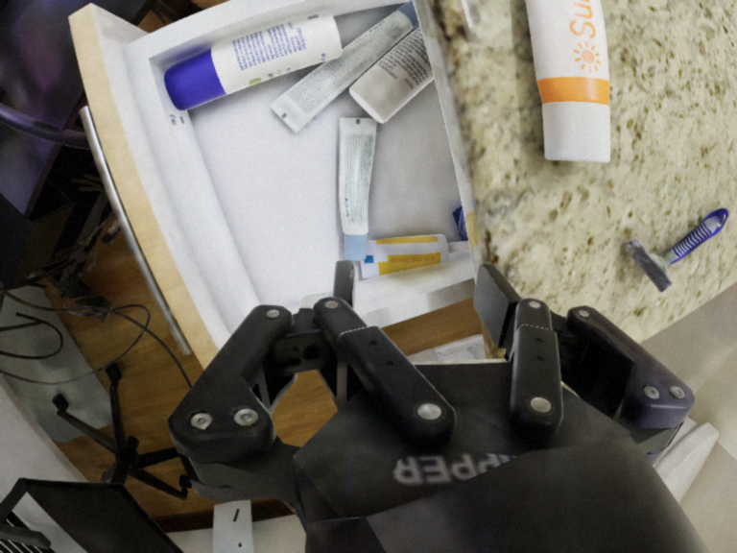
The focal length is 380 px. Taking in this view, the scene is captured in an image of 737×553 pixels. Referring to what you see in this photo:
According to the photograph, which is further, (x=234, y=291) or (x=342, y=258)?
(x=342, y=258)

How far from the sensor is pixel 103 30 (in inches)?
6.00

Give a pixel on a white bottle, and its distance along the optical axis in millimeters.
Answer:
(279,48), 212 millimeters

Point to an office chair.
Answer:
(106, 516)

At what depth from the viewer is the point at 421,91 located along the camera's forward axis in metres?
0.27

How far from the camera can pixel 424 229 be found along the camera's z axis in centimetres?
31.8

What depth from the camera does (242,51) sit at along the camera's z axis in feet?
0.68

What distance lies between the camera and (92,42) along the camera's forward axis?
147mm

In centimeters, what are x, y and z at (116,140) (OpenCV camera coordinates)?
(-14.1, -7.6, 17.3)

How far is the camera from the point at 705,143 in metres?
0.19

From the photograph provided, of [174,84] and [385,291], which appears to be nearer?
[174,84]

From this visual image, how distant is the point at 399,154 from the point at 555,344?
22.6cm

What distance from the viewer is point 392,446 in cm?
7.3

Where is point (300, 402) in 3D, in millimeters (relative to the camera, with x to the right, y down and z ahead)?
(-229, 427, 1235)

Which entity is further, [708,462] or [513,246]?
[708,462]

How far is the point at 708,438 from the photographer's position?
49.6cm

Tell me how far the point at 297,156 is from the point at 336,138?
0.03 m

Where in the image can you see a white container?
(371,95)

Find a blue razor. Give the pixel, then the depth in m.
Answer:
[712, 224], 0.208 m

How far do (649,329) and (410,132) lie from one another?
24.9 centimetres

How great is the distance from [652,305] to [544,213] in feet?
0.47
